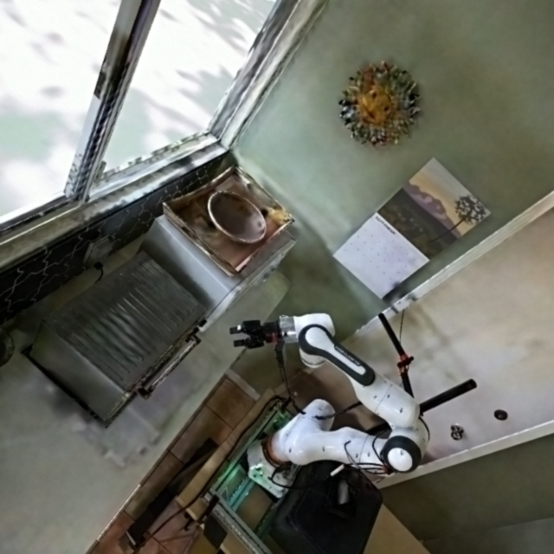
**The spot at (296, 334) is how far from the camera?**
1.42 m, roughly.

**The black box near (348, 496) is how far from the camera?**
1.55 m, roughly.

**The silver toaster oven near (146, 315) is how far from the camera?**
1.34 m, roughly.

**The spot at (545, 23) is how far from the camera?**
1.28 m, roughly.

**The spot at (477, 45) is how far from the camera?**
1.37 m, roughly.

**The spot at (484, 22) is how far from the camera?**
1.34 m, roughly.

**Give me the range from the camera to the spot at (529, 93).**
About 1.38 m from the camera.

